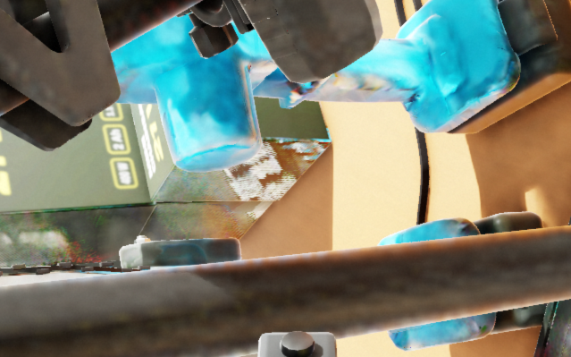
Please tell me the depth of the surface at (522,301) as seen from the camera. It's 23.0 cm away.
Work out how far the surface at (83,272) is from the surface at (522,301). Close to 22.3 cm.
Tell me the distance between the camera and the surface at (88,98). Approximately 19.1 cm.
